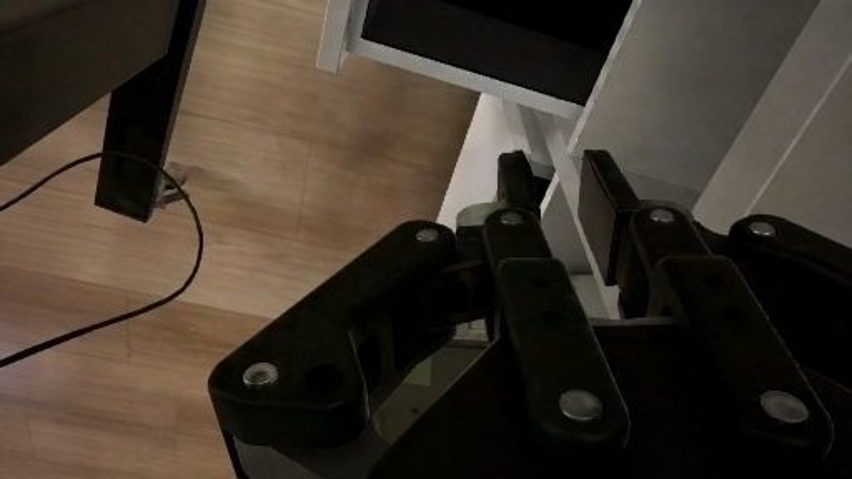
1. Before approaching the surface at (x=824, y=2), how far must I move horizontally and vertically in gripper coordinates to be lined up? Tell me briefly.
Shift 9.6 cm to the right and 3.9 cm up.
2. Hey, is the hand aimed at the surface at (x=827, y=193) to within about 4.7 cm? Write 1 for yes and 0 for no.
0
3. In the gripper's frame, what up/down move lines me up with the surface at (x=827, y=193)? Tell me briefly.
The gripper should go 1.9 cm down.
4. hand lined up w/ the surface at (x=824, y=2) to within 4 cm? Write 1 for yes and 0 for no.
0
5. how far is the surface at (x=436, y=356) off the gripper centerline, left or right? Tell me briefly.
3.3 cm to the left, more or less.
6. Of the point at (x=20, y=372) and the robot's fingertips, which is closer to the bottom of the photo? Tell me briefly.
The point at (x=20, y=372) is closer to the bottom edge than the robot's fingertips.
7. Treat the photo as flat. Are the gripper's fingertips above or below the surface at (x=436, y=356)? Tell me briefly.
The gripper's fingertips appear above the surface at (x=436, y=356) in the photo.
